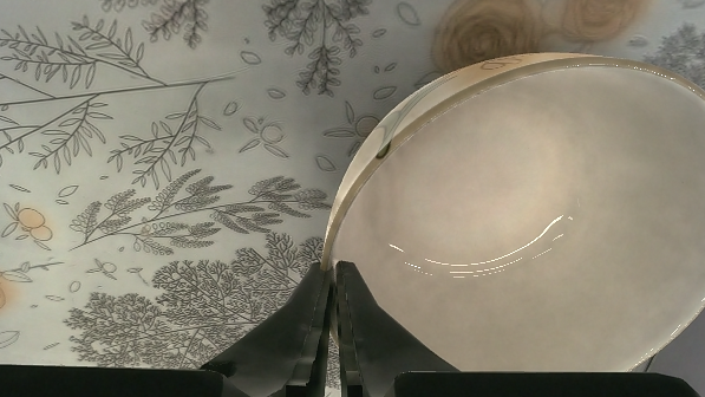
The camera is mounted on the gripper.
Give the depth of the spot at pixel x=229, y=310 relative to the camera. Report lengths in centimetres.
About 24.0 cm
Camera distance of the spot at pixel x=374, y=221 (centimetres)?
About 19.0 cm
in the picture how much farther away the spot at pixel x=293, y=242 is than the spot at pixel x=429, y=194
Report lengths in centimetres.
About 3.2 cm
